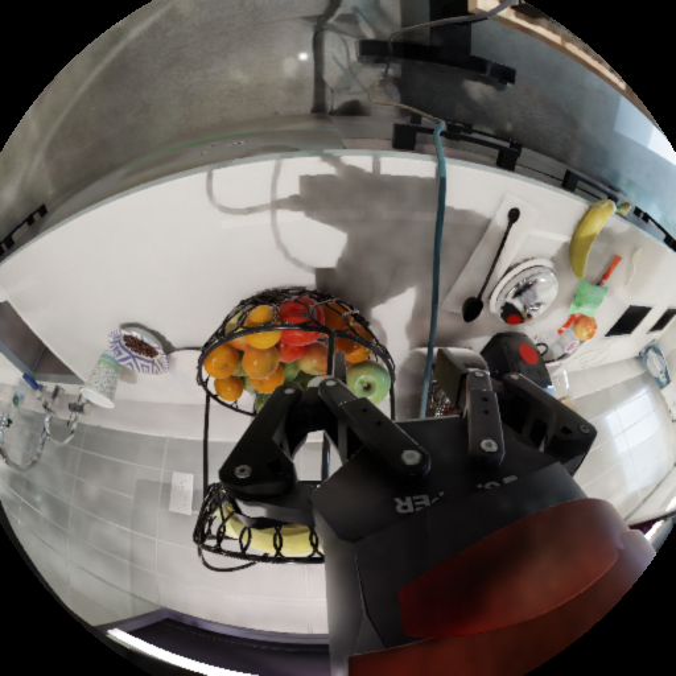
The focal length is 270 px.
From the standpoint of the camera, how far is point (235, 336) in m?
0.288

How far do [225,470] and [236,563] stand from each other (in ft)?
2.128

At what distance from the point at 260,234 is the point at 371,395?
253mm

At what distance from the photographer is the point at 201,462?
0.592 meters

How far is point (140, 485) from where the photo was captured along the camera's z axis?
0.526m

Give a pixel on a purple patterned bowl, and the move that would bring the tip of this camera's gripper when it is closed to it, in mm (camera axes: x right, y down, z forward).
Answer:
(115, 345), offset (-487, 0, 238)

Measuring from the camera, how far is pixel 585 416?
0.628m

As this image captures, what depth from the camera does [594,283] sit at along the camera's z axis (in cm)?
37.9

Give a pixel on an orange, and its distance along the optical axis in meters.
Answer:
[266,366], 0.334 meters

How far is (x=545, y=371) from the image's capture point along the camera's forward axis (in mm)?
424

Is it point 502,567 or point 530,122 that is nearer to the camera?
point 502,567

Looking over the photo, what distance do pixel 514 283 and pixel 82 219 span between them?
2.170 ft

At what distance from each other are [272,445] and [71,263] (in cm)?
49.5

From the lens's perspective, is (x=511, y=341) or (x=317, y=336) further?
(x=511, y=341)

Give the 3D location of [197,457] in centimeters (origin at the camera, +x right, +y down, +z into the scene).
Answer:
(-38.1, 32.4, 60.0)

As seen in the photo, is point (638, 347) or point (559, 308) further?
point (638, 347)

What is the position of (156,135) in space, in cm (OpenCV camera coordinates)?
(-77.0, -85.9, 70.1)

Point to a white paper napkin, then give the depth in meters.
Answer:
(453,303), 0.417 meters

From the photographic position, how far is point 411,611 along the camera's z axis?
21 millimetres

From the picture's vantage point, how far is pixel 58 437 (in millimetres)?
556
